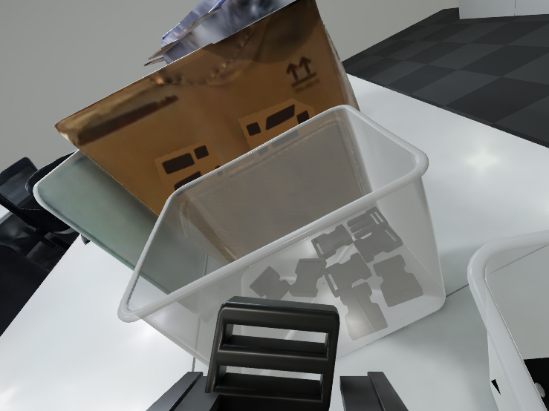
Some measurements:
[request] Can you estimate how far the surface at column 448, row 375 is from the surface at column 151, row 118?
(A) 131 mm
(B) 71 mm
(C) 242 mm
(D) 449 mm
[reply] D
[request] What's the z-distance of the translucent plastic container at column 368, row 208 from the camera?
(A) 101 mm
(B) 200 mm
(C) 395 mm
[reply] B
[request] Which lies at a shorter distance from the camera: the surface at column 448, row 375 or the surface at column 330, row 59?
(A) the surface at column 330, row 59
(B) the surface at column 448, row 375
[reply] B
